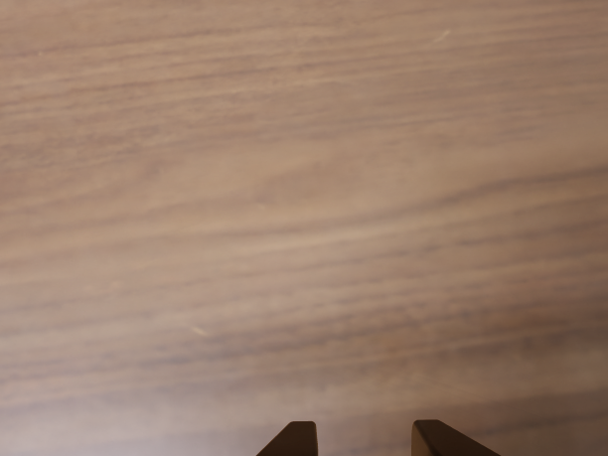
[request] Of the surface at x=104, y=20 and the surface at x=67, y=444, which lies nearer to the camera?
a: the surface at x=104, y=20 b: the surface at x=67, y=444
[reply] b: the surface at x=67, y=444
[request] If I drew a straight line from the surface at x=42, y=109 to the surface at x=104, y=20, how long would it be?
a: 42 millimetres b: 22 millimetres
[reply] a: 42 millimetres
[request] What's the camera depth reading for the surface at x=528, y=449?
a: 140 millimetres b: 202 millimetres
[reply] b: 202 millimetres
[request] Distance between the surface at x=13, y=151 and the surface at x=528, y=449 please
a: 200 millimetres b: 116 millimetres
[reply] a: 200 millimetres
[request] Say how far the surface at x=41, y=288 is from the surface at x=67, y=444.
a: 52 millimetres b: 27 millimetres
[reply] a: 52 millimetres
